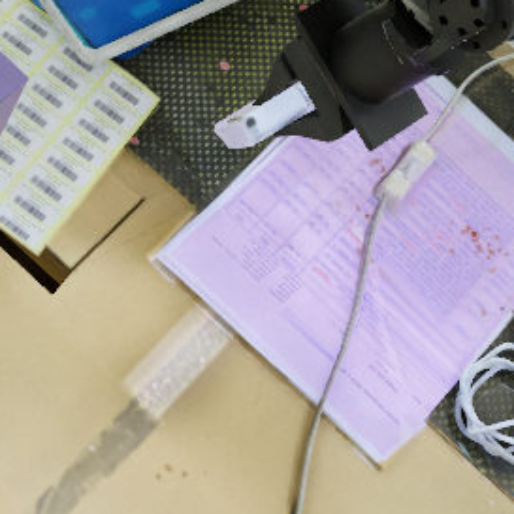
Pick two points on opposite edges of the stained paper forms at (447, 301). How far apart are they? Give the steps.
Real size ≈ 11.4 cm
Endpoints: (374, 239), (493, 340)
Size in the image = √((493 - 374)² + (340 - 239)²) = 156 px
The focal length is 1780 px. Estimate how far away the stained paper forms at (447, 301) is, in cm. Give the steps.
Distance from the camera = focal length × real size / size in the image = 1780 × 11.4 / 156 = 130.1 cm
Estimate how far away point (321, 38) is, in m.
1.161
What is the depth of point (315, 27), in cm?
116.1
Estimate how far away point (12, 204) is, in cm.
122.9
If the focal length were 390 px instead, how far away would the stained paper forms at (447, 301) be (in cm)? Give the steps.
Distance from the camera = focal length × real size / size in the image = 390 × 11.4 / 156 = 28.5 cm
